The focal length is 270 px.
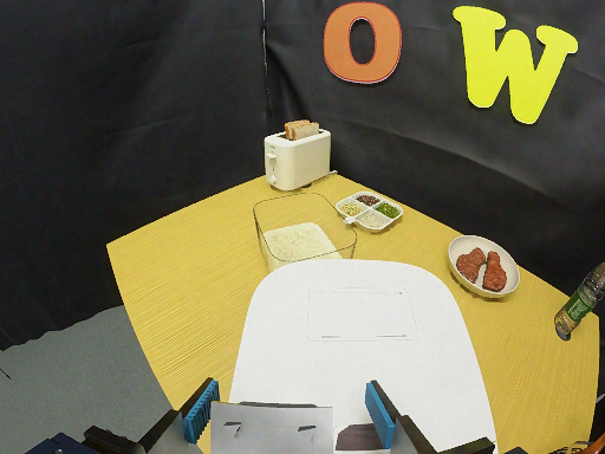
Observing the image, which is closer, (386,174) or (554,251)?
(554,251)

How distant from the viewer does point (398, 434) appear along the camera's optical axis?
0.086 metres

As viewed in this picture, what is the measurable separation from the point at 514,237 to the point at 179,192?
4.541ft

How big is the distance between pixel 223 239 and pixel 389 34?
0.815 m

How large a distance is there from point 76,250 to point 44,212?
26.1 cm

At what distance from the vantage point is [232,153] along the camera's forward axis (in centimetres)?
114.6

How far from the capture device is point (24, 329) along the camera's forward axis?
882mm

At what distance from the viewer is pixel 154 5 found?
0.663 meters

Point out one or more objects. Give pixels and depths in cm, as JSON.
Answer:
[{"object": "white round plate", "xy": [508, 267], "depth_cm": 54.1}, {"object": "clear bottle", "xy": [574, 307], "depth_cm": 33.9}, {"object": "white toaster", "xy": [297, 157], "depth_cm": 78.4}, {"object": "bread slice", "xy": [301, 133], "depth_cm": 80.9}, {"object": "white divided dish", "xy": [368, 211], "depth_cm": 73.2}]

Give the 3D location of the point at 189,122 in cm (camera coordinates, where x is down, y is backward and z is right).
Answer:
(-45.4, -102.2, -49.0)

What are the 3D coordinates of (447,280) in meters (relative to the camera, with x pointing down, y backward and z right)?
(0.124, -0.540, 0.333)

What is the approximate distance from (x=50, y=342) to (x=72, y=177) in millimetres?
1063

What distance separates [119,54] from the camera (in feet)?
2.350

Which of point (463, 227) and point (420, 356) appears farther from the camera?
point (463, 227)

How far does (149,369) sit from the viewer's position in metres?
1.003

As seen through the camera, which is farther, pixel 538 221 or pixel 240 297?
pixel 538 221

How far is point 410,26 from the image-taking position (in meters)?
0.624

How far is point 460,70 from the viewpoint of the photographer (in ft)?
1.943
